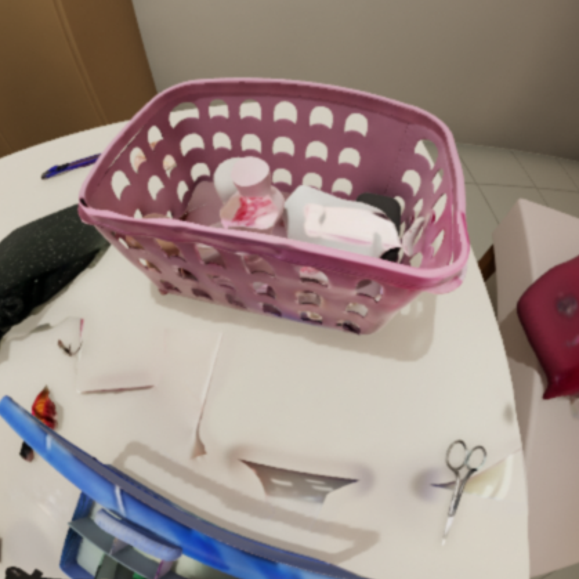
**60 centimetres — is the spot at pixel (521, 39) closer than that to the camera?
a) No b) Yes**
a) No

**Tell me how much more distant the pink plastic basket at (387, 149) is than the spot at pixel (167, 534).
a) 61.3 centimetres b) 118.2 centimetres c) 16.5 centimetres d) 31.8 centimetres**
c) 16.5 centimetres

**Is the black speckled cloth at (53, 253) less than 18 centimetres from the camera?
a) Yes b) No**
b) No

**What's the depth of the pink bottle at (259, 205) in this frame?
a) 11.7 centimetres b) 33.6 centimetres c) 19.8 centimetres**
c) 19.8 centimetres

